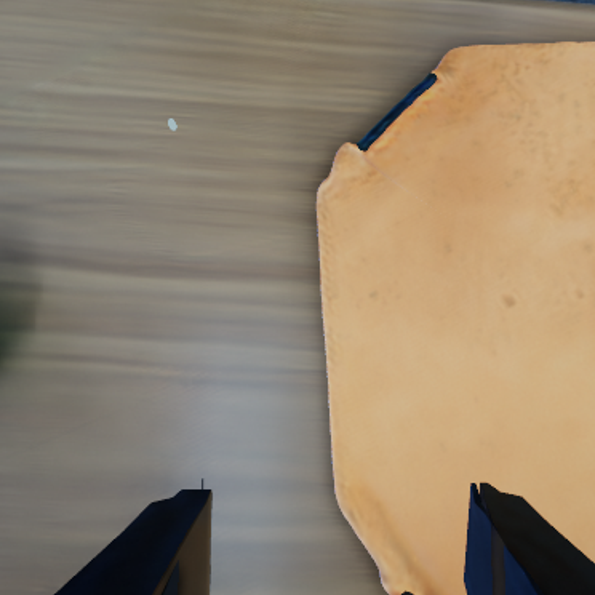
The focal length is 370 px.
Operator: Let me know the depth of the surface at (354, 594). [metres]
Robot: Estimated at 0.194 metres.
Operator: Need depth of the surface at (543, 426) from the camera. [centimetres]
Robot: It's roughly 17.5 centimetres from the lens.
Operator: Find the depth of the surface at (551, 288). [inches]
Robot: Somewhere near 6.5 inches.
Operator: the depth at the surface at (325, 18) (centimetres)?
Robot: The surface at (325, 18) sits about 15.5 centimetres away.
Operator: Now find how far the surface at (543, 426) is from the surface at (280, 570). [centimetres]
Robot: Best guess: 13.6 centimetres.
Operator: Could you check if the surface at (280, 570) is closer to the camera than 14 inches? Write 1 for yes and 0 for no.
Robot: 1
